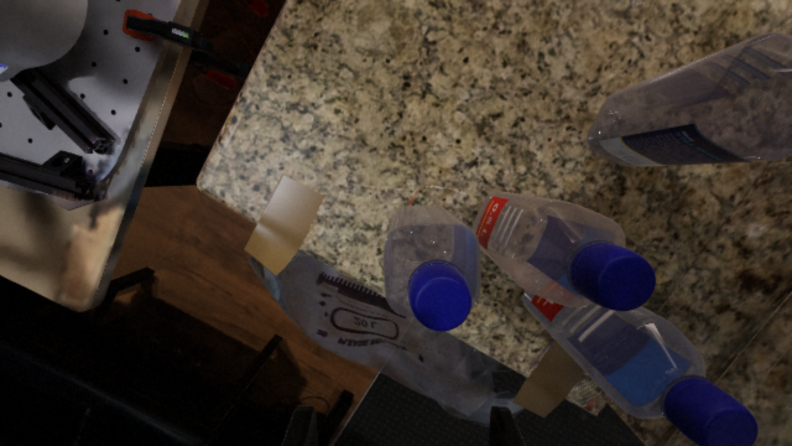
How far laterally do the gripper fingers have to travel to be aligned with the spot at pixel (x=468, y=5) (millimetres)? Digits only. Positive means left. -65
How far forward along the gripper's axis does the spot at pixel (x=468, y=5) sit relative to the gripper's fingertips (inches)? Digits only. 8.3
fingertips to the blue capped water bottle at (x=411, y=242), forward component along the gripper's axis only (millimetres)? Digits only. 65
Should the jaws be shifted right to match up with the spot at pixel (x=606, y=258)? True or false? true
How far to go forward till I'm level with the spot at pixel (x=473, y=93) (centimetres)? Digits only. 20.8
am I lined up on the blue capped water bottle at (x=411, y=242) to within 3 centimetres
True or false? false
